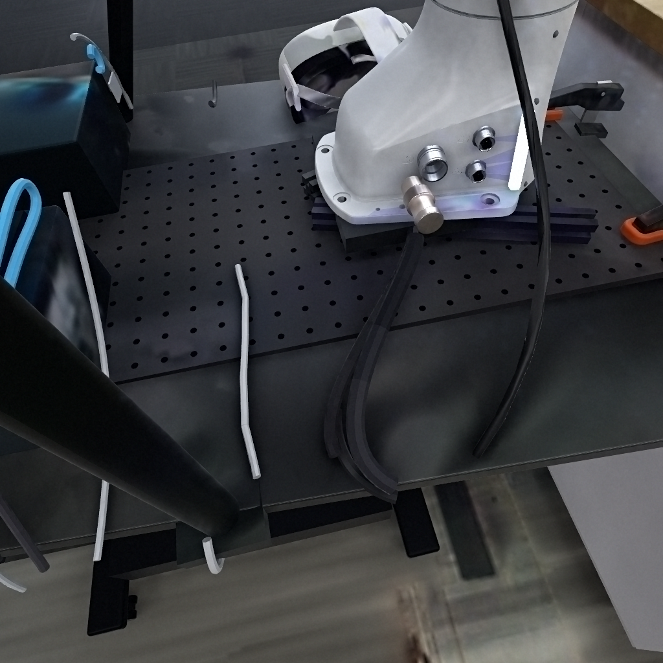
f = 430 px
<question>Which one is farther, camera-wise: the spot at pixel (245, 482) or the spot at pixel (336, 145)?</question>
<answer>spot at pixel (336, 145)</answer>
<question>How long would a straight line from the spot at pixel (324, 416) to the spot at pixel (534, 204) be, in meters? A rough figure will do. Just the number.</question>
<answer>0.31</answer>
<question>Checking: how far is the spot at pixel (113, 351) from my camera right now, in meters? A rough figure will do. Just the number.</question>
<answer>0.37</answer>
